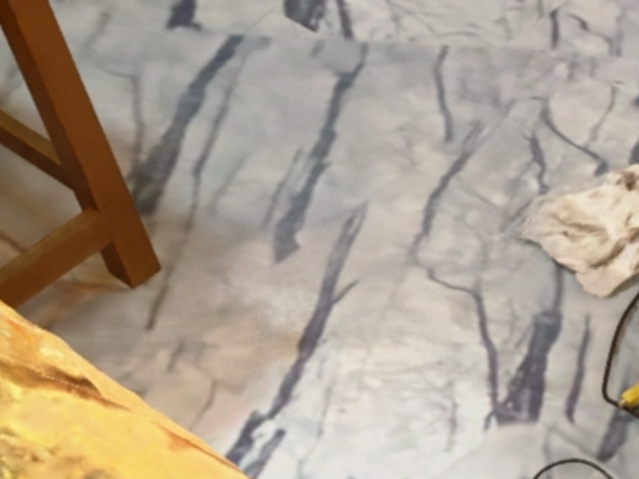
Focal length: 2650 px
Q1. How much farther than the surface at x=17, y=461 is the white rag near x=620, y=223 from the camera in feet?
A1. around 3.4 feet

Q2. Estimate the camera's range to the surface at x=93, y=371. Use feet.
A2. around 7.0 feet

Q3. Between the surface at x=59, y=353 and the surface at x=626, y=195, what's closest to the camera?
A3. the surface at x=59, y=353

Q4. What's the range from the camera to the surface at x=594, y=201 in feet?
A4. around 10.2 feet

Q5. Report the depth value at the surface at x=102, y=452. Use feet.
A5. around 6.7 feet

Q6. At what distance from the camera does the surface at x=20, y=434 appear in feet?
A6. around 6.8 feet

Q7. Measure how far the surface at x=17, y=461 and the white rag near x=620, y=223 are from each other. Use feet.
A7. around 3.9 feet

